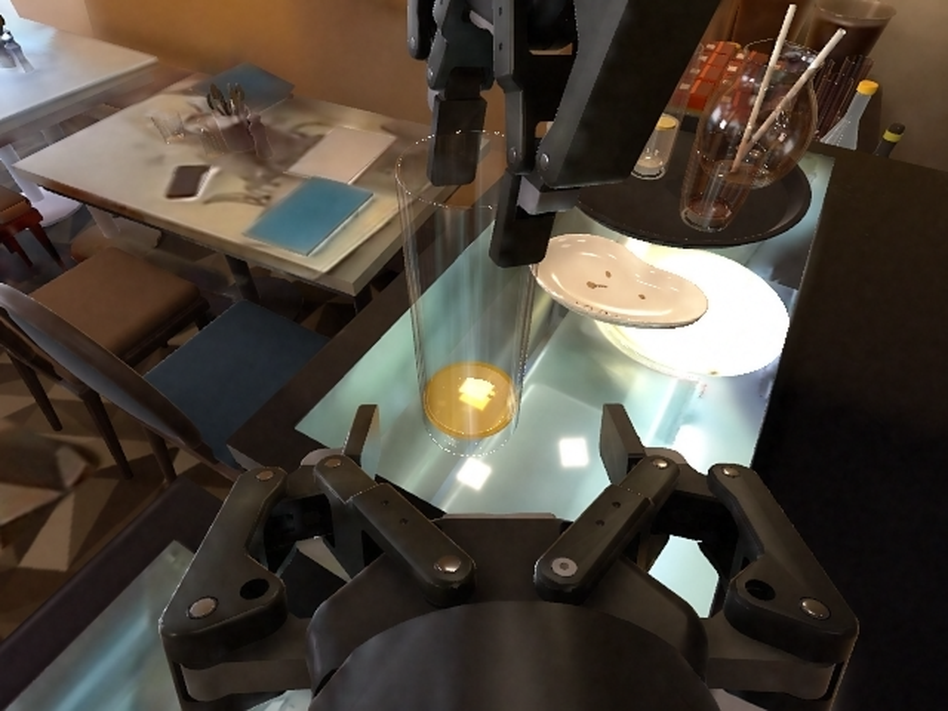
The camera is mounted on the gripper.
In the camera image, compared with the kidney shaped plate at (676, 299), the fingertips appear lower.
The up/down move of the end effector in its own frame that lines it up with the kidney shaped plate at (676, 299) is 2.7 in down.
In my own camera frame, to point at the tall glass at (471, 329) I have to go up.
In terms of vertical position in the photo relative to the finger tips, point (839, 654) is further down.
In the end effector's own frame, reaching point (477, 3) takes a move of 0.2 in to the left, 5.6 in up and 0.7 in forward.
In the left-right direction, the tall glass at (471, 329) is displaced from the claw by 0.3 in to the left.
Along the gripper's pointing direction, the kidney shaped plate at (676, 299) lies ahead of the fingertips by 15.0 in.
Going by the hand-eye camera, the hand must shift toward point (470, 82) up.
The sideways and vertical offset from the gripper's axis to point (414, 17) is 1.2 in to the left and 5.7 in up.
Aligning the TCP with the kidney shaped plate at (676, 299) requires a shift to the right.
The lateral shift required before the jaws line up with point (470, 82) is 0.3 in to the left.
